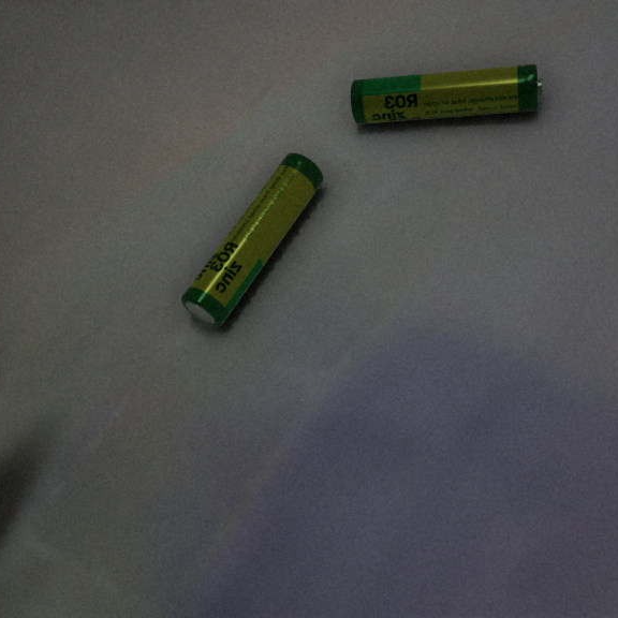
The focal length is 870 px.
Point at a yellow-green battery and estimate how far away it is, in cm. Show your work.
Pixel: (412, 101)
Opposite edges: (350, 101), (542, 86)
Size in the image = sqrt((542 - 350)^2 + (101 - 86)^2) = 193 px
Physical size ≈ 4.3 cm
Distance = focal length * physical size / size in the image = 870 * 4.3 / 193 = 19.4 cm
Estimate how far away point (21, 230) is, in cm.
21.6
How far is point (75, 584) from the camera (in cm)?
16.3
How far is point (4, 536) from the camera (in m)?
0.171
